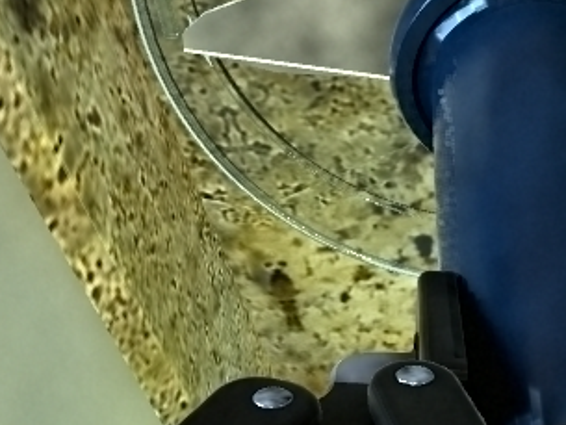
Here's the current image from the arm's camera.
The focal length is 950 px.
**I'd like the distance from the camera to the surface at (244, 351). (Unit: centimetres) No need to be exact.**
54 centimetres.

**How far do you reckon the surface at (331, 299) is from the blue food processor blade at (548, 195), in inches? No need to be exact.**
15 inches.

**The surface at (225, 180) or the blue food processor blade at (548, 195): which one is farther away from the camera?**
The surface at (225, 180).

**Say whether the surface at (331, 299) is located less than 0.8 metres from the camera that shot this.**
Yes.

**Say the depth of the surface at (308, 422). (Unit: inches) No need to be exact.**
4 inches.

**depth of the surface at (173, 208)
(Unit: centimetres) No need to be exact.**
46 centimetres.

